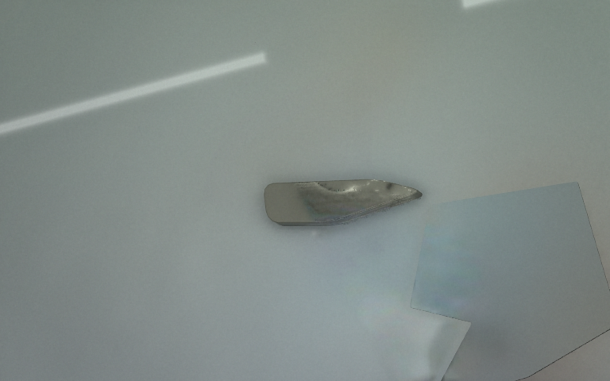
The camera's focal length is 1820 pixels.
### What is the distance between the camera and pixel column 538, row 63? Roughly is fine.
5 feet

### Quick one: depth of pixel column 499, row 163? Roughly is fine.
5 feet

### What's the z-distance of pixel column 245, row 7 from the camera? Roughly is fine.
5 feet

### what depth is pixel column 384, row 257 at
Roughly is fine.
5 feet

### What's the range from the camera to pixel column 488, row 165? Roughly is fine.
5 feet

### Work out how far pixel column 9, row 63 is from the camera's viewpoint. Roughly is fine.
5 feet

